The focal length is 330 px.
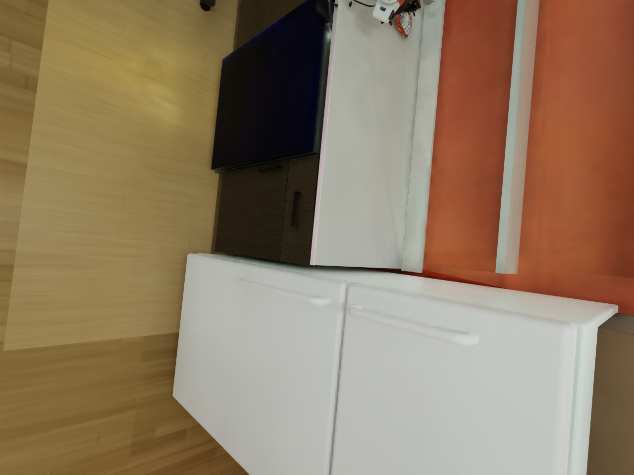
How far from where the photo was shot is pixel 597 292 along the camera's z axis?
1105mm

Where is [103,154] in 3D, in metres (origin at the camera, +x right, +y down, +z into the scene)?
(-0.949, -0.368, 1.461)

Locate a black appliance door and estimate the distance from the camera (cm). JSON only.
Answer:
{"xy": [255, 75], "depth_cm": 150.9}

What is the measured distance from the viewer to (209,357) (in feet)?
4.609

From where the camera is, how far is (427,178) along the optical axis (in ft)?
5.140

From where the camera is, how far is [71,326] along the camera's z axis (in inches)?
55.42

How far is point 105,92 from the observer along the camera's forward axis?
1.456m

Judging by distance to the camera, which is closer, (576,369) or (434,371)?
(576,369)

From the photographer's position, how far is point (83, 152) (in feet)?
4.628

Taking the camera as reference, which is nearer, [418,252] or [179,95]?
[418,252]

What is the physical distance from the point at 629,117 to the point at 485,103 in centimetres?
48.7

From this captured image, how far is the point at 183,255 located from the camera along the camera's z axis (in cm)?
172.8

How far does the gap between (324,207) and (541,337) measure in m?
0.800

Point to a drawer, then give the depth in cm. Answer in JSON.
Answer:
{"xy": [299, 167], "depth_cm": 130.4}

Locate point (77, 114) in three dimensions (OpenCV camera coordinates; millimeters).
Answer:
(-1013, -520, 1389)

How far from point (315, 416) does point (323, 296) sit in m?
0.343

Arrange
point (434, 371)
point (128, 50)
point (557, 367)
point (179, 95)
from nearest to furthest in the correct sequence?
point (557, 367) < point (434, 371) < point (128, 50) < point (179, 95)

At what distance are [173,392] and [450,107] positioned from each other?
191.5 cm

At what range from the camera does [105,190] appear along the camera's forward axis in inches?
58.02
